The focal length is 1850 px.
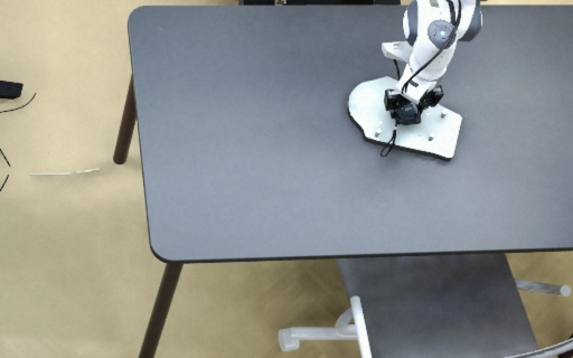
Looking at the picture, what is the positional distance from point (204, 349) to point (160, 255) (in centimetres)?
76.7

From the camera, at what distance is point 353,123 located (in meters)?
4.466

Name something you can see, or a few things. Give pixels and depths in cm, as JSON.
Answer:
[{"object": "dark blue tape measure", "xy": [407, 111], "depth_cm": 447.9}]

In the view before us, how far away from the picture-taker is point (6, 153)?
5.081m

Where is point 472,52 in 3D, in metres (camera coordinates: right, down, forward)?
(0.467, -0.318, 4.634)

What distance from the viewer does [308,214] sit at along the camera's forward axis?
4.323 meters

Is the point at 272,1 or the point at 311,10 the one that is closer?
the point at 311,10

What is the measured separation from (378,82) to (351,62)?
9.0cm

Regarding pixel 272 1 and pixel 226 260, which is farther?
pixel 272 1

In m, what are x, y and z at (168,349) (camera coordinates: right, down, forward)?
(-0.312, 0.451, 4.892)

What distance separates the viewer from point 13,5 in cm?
531.7

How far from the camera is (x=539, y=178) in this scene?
4.491 meters

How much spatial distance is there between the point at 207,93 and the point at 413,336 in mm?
787

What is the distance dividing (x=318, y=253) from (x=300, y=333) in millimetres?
653

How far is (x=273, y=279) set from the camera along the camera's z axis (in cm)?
505.0

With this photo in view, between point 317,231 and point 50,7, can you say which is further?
point 50,7

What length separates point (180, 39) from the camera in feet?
14.730

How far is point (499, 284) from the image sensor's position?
467.5 centimetres
